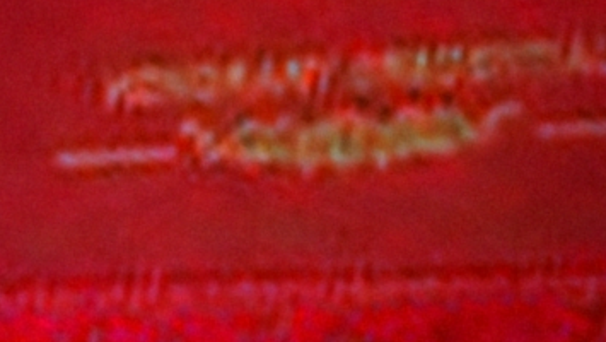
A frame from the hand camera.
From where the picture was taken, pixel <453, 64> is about 13.3 cm away.
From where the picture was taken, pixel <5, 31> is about 13.6 cm away.
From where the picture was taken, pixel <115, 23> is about 13.5 cm away.
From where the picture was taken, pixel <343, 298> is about 13.7 cm away.
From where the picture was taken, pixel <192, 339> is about 13.9 cm away.
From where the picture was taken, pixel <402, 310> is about 13.7 cm away.
